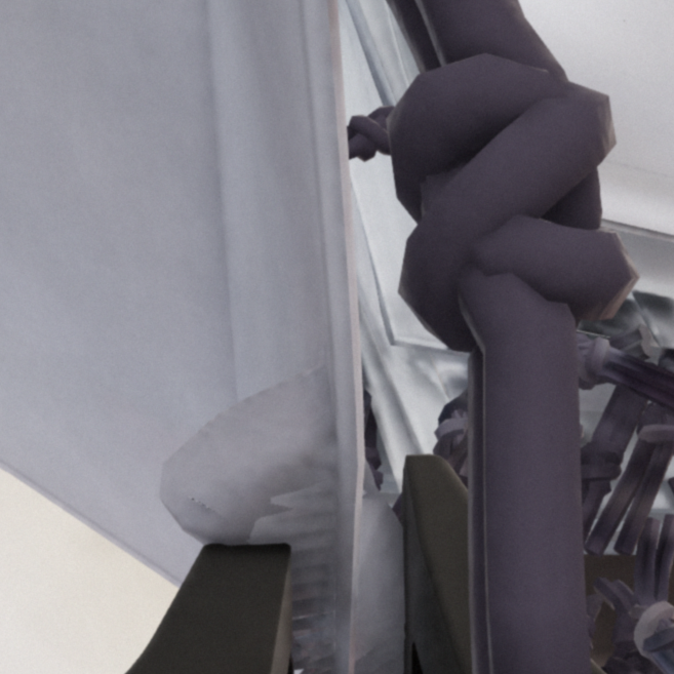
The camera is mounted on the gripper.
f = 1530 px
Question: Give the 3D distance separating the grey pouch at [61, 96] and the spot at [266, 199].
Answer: 4.7cm

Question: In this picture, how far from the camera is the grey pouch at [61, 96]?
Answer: 15.6cm

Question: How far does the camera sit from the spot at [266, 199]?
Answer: 11.8cm

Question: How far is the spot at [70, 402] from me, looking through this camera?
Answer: 20.3cm

